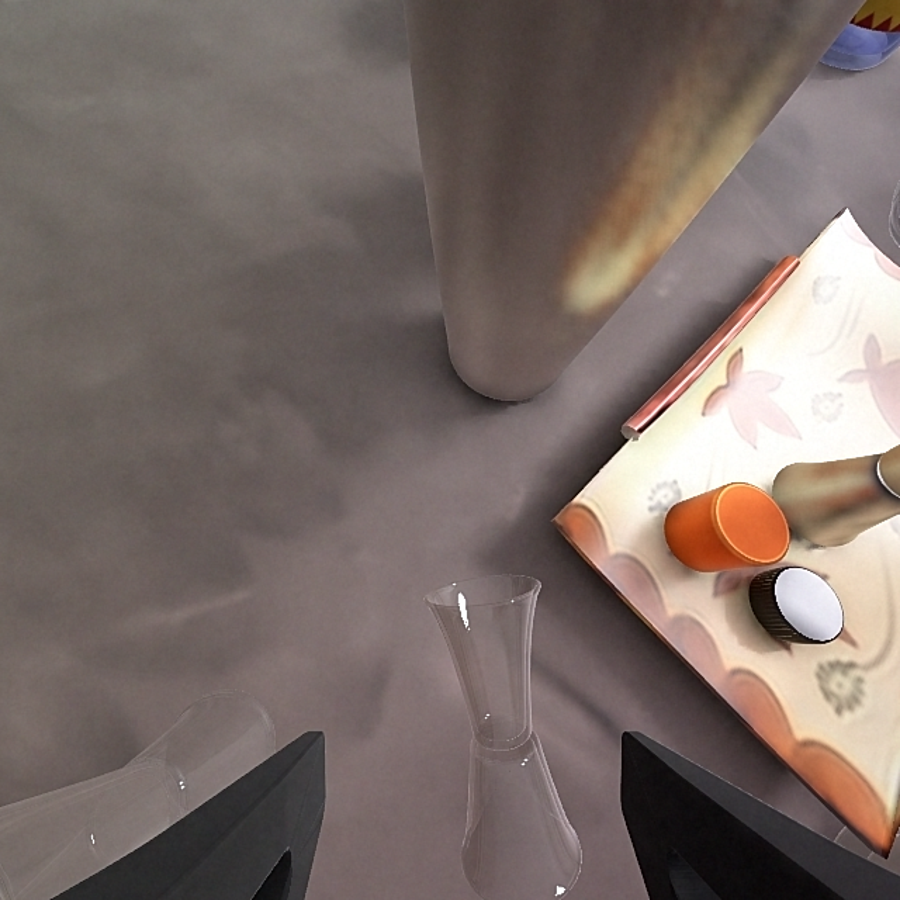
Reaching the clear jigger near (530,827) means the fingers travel 2 cm to the right, 7 cm down and 5 cm forward.
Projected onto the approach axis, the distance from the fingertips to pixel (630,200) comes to 2 cm.
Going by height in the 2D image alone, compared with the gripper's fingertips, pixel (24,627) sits higher.
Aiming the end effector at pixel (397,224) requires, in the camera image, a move up.
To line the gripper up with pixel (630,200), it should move 3 cm to the right and 11 cm up.
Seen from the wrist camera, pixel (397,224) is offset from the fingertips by 4 cm to the left.
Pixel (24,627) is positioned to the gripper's left.
